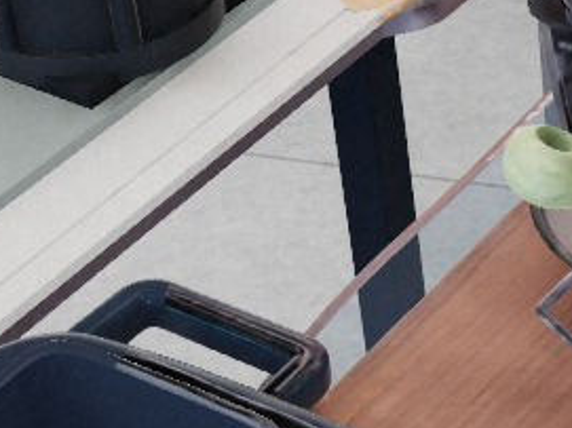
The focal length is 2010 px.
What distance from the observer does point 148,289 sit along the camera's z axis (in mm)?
536

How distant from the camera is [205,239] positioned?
1.775 metres

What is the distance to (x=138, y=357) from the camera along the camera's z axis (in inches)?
19.92

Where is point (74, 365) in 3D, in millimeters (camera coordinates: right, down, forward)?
(-53, 38, 511)

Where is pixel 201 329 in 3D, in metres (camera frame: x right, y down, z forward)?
(-0.022, 0.030, 0.527)

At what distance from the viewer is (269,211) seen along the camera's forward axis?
179.6 centimetres

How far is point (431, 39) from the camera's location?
1997mm

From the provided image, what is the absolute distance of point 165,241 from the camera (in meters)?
1.781

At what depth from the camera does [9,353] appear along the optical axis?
51.5 cm

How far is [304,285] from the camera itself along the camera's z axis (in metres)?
1.703

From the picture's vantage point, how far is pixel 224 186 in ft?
6.027
